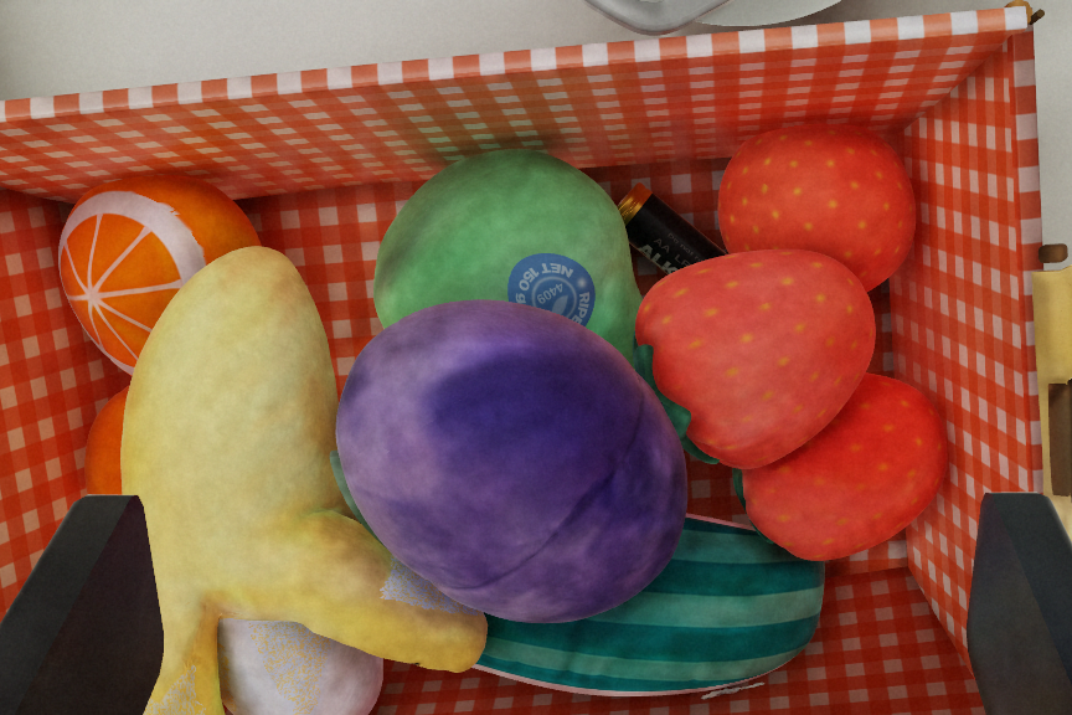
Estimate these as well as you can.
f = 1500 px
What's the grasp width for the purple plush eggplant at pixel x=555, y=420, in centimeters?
8.0 cm.
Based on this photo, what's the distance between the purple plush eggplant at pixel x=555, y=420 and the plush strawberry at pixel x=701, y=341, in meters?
0.043 m.
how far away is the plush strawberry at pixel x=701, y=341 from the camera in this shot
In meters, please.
0.328 m.
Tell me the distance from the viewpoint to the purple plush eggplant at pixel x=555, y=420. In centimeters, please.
30.2 cm.
